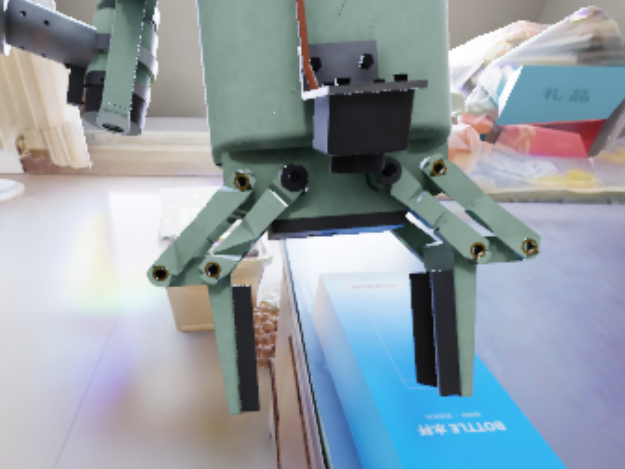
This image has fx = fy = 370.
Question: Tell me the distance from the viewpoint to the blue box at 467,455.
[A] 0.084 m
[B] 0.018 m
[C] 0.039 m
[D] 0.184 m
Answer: D

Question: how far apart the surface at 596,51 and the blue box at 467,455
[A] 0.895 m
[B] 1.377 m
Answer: B

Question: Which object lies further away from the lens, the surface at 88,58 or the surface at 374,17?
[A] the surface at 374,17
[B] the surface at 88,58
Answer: B

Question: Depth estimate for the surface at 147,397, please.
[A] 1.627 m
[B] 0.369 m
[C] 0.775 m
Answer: C

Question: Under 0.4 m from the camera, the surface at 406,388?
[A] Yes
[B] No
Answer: A

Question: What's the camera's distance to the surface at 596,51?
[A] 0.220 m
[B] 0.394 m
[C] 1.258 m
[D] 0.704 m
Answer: C

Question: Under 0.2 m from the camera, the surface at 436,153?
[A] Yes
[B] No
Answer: A

